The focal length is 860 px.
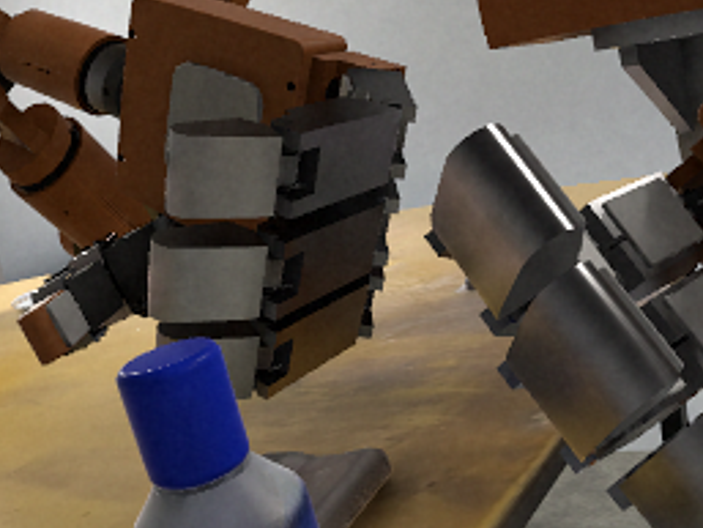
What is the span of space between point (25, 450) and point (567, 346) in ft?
2.37

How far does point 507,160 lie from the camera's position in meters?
0.17

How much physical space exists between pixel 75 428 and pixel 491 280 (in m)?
0.69

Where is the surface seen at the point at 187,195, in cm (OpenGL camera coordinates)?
(-5.5, 2.3, -28.4)

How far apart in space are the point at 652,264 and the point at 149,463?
0.586ft

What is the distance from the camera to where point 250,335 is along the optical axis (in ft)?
1.04

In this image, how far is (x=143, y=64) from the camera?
0.46 m

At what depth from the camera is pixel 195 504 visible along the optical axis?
13.0 centimetres

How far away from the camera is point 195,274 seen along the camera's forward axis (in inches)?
11.54

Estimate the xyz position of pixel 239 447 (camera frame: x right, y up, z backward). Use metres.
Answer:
(-0.018, -0.029, -0.135)

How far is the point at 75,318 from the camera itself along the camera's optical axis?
0.40m

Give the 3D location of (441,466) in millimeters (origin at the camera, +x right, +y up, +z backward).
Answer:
(53, -120, -503)

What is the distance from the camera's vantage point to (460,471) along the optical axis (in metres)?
0.49

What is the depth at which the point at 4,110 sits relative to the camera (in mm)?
567

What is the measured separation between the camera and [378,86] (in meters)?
0.36
